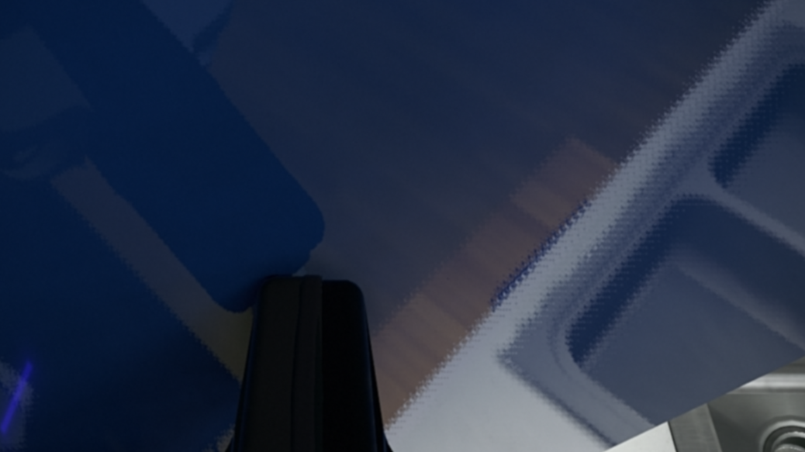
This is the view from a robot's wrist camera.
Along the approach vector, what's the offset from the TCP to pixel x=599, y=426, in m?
Approximately 0.093 m
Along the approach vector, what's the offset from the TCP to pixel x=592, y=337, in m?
Approximately 0.048 m
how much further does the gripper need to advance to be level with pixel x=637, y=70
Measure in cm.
Approximately 0.8 cm
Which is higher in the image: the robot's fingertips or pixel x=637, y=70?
Pixel x=637, y=70
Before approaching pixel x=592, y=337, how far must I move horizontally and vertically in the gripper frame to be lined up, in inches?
2.1 in to the right, then 1.5 in down
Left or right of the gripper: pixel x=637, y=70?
Right
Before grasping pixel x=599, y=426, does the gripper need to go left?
No
